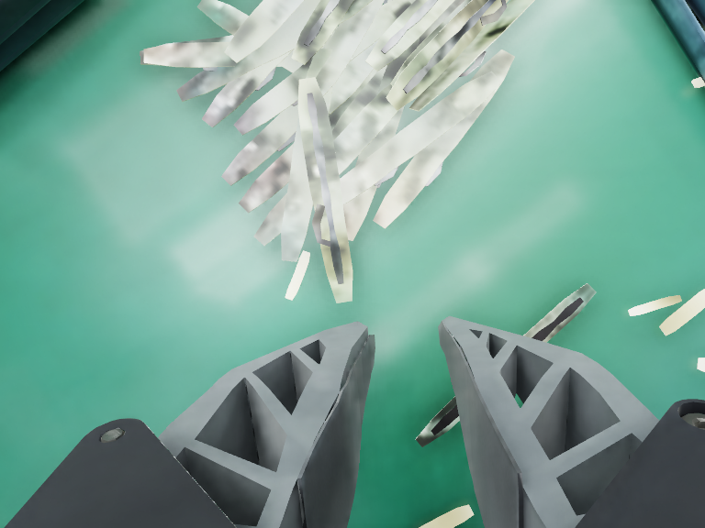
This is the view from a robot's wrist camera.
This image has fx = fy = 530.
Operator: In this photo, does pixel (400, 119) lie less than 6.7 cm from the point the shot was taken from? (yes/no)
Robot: No.
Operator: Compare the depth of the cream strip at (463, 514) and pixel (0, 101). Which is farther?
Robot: pixel (0, 101)
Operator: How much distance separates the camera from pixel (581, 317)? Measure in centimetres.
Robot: Close to 14.9 cm.
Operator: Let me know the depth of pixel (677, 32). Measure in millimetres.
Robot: 154 mm from the camera.
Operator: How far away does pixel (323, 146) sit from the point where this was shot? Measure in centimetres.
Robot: It's roughly 15.4 cm from the lens.
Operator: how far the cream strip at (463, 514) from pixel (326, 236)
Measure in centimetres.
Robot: That's roughly 8.5 cm.
